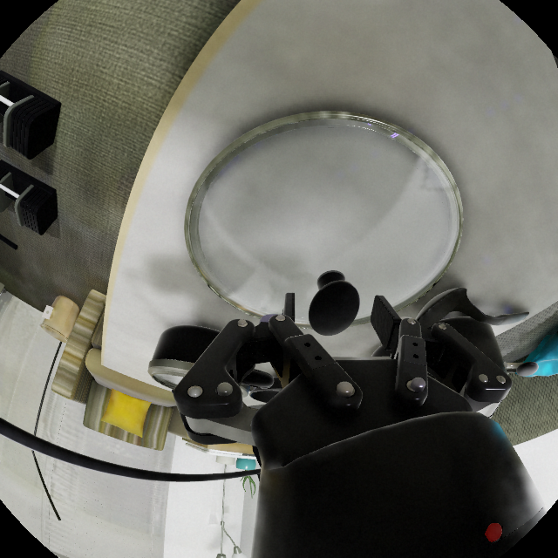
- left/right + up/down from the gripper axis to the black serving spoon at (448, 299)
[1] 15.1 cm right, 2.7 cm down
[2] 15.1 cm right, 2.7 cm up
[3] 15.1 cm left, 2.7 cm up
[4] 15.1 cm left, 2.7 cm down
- [1]
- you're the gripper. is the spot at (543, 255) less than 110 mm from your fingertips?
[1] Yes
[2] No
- [2]
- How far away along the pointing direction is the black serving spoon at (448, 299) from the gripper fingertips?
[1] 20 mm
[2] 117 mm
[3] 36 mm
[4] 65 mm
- [4]
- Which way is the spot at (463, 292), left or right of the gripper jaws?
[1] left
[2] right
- [2]
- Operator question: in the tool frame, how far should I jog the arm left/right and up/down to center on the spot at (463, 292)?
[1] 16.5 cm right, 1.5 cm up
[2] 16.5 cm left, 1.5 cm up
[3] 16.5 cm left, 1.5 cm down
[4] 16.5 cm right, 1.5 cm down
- [4]
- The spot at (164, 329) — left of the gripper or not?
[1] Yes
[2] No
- [1]
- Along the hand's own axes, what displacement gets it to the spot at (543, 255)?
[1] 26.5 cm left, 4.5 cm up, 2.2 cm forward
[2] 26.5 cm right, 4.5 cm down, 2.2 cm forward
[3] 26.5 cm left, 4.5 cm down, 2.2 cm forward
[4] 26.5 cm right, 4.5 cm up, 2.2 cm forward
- [4]
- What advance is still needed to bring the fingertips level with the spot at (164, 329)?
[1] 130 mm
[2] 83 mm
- [1]
